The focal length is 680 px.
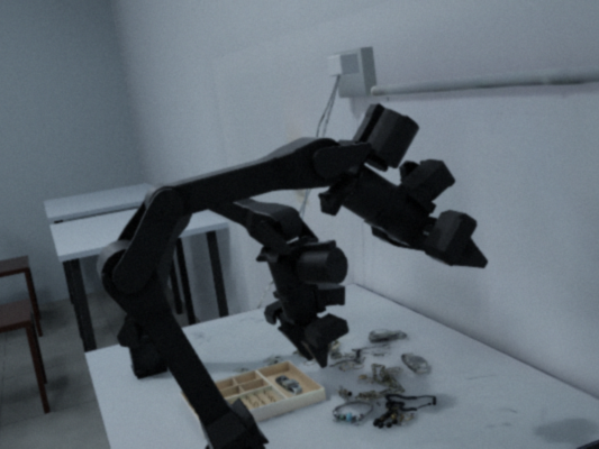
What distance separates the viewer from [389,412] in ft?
3.58

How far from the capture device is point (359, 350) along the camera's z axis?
1.34 m

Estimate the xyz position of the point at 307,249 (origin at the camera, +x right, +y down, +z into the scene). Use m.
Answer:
(0.012, 0.040, 1.080)

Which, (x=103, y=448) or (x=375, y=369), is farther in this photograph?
(x=103, y=448)

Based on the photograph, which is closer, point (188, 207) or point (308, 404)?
point (188, 207)

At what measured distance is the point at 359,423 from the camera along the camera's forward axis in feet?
3.54

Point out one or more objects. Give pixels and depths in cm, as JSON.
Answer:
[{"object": "silver charm bangle", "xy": [335, 414], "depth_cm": 111.0}, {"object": "black beaded bracelet", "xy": [380, 421], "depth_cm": 107.6}]

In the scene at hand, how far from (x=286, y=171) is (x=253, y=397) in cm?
55.2

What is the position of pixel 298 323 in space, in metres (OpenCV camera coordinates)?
(-0.002, 0.163, 1.121)

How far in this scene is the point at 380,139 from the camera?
81.7 centimetres

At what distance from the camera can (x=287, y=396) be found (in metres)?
1.21

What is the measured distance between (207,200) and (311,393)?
53.7 cm

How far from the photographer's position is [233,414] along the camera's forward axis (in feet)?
2.62

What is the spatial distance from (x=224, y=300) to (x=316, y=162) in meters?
2.35

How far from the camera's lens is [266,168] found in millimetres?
774

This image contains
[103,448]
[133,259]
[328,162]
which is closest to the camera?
[133,259]

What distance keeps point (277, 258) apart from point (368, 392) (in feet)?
0.96

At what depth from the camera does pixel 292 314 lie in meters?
1.12
